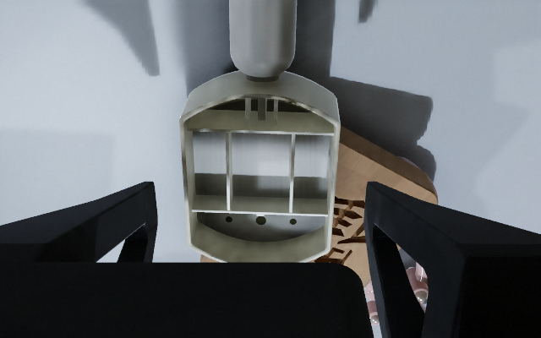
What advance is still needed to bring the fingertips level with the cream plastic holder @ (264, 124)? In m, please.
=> around 0.014 m
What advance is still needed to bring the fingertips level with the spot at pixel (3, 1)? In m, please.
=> around 0.016 m
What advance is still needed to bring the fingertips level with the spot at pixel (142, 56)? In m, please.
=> around 0.029 m
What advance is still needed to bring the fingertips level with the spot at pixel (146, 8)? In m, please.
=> around 0.026 m
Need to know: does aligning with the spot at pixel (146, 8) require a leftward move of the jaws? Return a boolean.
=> true
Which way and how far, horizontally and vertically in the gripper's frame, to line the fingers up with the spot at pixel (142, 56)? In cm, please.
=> 3.7 cm to the left, 3.5 cm up
